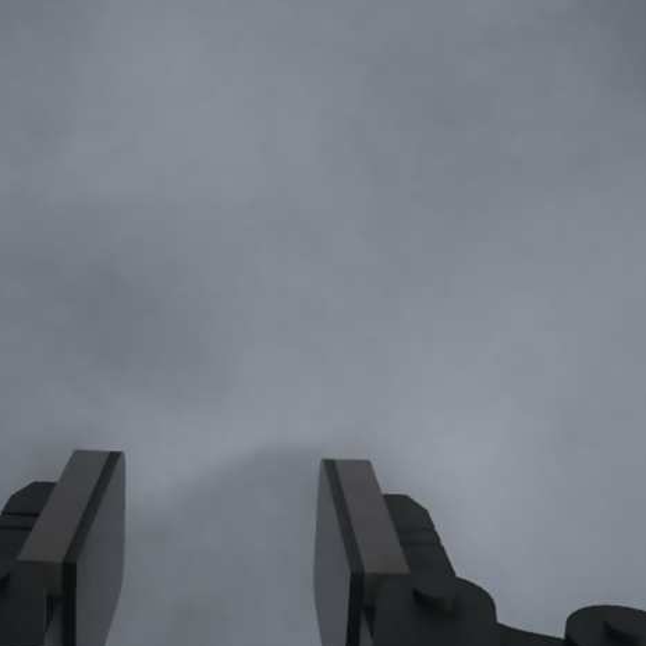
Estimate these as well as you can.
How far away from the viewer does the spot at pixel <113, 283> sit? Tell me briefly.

Roughly 168 mm.

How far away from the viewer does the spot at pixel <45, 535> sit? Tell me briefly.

Roughly 123 mm.

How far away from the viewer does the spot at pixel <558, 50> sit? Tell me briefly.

Roughly 156 mm.

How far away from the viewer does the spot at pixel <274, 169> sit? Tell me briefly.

Roughly 158 mm.

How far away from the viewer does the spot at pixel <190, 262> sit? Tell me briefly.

Roughly 164 mm.

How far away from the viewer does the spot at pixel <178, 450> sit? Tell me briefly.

Roughly 180 mm.

